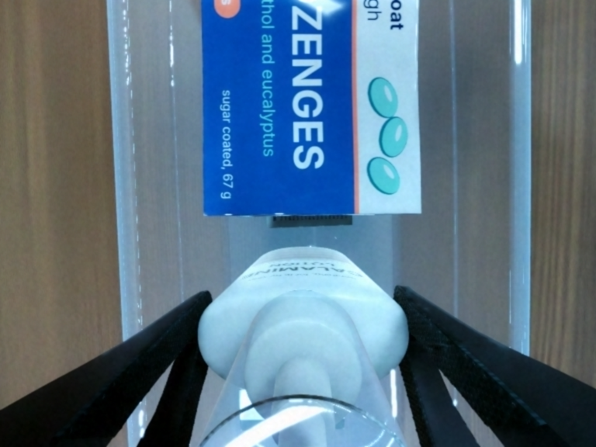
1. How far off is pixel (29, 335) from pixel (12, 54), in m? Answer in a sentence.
Measured point to point, pixel (12, 54) and pixel (29, 335) are 0.190 meters apart.
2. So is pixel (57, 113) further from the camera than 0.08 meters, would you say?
Yes.
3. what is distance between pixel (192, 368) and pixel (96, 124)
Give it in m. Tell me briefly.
Straight-line distance, pixel (192, 368) to pixel (96, 124): 0.184 meters.
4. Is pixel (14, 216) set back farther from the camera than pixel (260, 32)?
Yes.
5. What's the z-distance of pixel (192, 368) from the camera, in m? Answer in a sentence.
The photo places pixel (192, 368) at a depth of 0.082 meters.
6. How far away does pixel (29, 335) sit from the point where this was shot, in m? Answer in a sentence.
Measured from the camera, pixel (29, 335) is 0.194 meters away.
